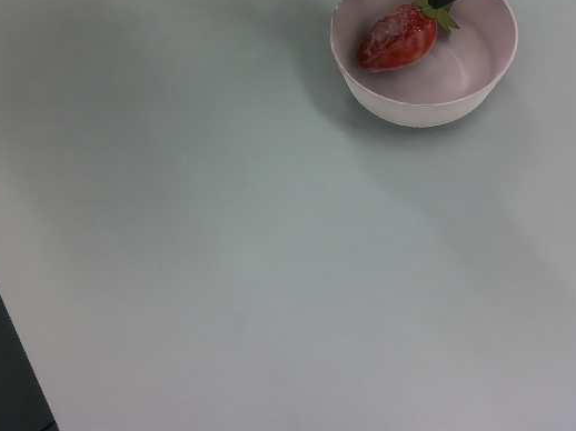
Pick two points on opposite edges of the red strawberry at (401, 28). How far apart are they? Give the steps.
True size ≈ 4.0 cm
Edge pixels: (388, 11), (423, 56)
Size in pixels = √((423 − 388)² + (56 − 11)²) = 57 px
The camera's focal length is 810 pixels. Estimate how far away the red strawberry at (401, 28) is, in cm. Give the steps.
Distance = focal length × true size / size in pixels = 810 × 4.0 / 57 = 56.8 cm
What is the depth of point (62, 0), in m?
0.64
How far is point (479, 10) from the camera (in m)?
0.55
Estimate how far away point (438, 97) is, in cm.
54.6
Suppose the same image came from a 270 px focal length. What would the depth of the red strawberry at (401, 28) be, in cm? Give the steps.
Distance = focal length × true size / size in pixels = 270 × 4.0 / 57 = 18.9 cm
